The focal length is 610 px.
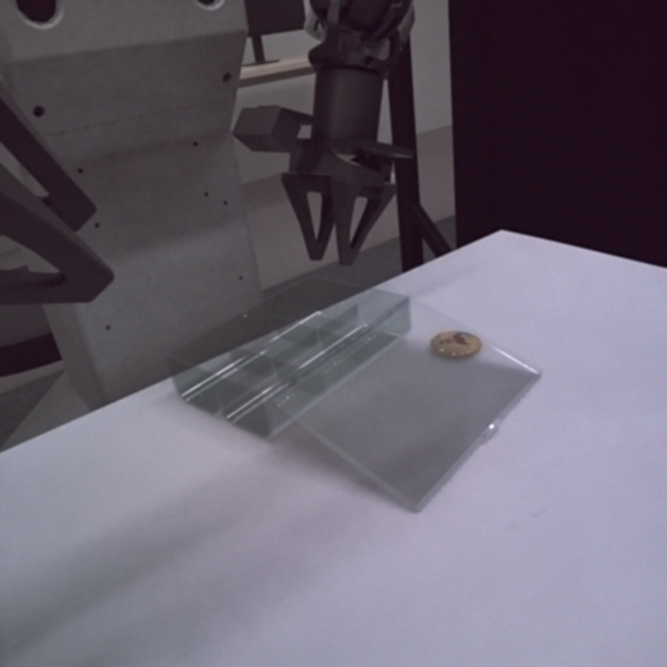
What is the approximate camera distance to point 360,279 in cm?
231.0

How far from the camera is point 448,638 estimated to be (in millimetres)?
290

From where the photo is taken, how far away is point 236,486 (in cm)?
40.6

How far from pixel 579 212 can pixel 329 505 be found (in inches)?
65.44

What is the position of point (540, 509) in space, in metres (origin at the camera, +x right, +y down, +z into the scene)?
(0.122, 0.103, 0.355)

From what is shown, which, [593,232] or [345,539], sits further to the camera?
[593,232]

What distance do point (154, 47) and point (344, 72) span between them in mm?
144

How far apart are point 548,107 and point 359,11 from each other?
4.842ft

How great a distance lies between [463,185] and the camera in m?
2.065

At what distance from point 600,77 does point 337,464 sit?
155.9 cm

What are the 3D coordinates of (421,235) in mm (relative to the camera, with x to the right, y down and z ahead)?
(264, -296, 1829)

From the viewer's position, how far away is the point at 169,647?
0.305m

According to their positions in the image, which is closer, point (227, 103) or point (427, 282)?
point (227, 103)

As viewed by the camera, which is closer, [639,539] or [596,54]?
[639,539]

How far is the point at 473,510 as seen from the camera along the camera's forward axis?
36.1 centimetres

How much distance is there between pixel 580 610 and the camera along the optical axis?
29.5cm

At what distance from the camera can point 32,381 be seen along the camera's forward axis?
6.269ft

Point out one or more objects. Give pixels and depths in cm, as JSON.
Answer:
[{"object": "clear divided box", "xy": [364, 355], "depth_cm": 46.9}]
